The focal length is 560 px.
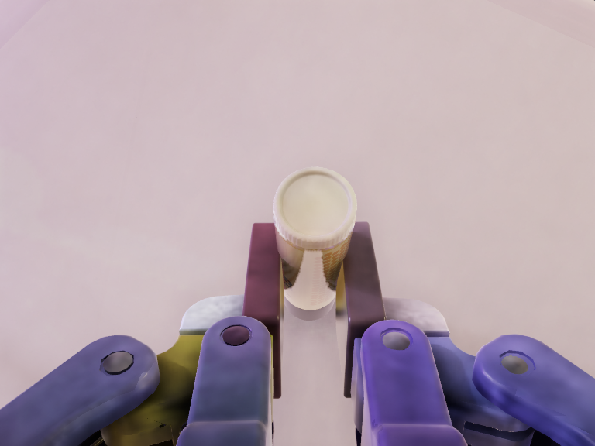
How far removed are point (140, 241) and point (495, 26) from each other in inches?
6.19

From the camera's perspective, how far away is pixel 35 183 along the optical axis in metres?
0.196

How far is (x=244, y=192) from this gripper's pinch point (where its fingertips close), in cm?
6.1

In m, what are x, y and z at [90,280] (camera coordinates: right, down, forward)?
(-0.068, 0.019, 0.182)

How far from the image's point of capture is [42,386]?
0.085m

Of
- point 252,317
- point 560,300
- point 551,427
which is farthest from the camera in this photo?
point 560,300

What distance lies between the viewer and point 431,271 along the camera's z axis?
0.594ft

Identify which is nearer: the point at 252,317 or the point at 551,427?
the point at 551,427

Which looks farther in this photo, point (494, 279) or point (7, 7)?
point (7, 7)

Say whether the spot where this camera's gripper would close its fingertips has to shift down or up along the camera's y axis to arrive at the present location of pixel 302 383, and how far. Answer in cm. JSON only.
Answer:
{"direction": "down", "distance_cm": 4.0}

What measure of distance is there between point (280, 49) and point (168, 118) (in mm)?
51

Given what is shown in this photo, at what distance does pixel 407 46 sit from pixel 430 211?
6.9cm

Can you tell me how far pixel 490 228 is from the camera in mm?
186

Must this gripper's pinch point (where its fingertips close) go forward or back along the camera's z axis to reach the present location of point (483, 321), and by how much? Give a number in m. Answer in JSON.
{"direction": "forward", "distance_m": 0.035}

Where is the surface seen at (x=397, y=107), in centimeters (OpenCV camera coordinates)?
(3.7, -4.3, 20.4)

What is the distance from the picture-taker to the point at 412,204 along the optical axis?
0.190 meters

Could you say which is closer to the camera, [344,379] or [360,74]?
[344,379]

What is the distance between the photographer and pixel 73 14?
0.223m

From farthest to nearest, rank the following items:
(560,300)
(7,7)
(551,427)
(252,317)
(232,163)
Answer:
(7,7)
(232,163)
(560,300)
(252,317)
(551,427)

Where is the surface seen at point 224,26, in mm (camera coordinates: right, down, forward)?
(-29, -78, 219)

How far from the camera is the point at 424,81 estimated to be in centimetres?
20.8

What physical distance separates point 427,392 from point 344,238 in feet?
0.110

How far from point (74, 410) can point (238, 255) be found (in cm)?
10.6

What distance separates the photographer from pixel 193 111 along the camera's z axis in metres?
0.205

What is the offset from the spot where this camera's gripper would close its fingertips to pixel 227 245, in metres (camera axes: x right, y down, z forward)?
(-0.027, -0.001, 0.046)

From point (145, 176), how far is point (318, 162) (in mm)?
61

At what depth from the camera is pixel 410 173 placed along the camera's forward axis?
0.638 ft
